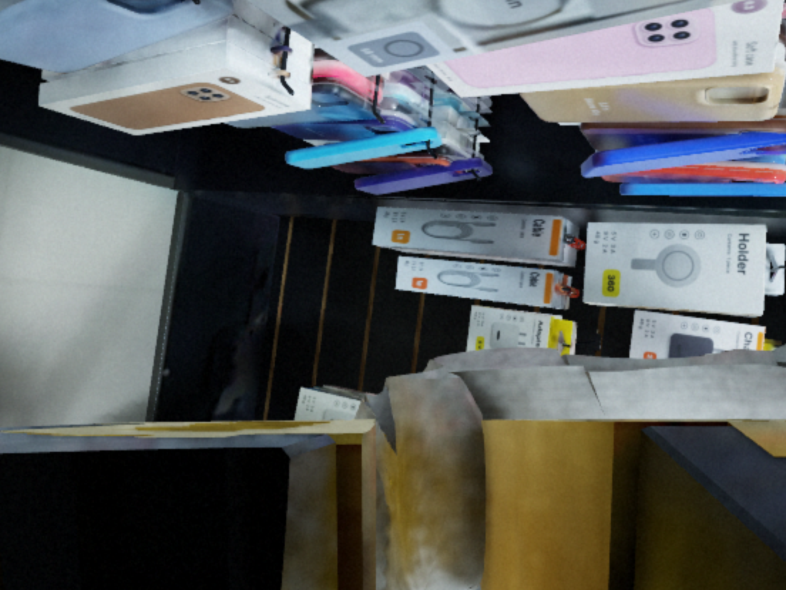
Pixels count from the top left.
Which way and how far, horizontally and vertically, to line the fingers up with the tan phone case @ <763, 90>?
A: 8.4in right; 3.2in down
B: 8.4in right; 3.2in up
C: 8.4in left; 3.2in up
D: 8.4in left; 3.2in down
Answer: B
Estimate how much forward motion is left before the fingertips come level with the tan phone case @ <763, 90>.
A: 5.6in
B: 11.9in
Answer: B
